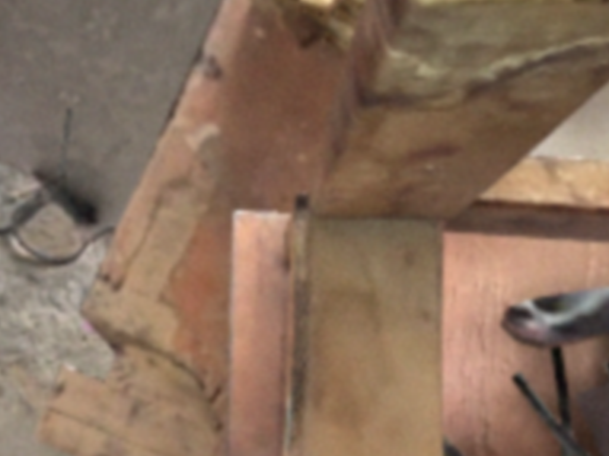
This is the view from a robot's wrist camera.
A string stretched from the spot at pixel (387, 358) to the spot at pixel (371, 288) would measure 0.02 meters.
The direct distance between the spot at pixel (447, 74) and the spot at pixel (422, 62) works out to 0.01 meters.
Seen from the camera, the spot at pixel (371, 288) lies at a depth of 0.27 meters.
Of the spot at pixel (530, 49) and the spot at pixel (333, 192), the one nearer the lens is the spot at pixel (530, 49).
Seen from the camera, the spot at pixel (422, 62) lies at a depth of 0.16 meters.
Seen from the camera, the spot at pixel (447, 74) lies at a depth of 0.16 meters.
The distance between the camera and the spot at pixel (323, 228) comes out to 0.27 meters.
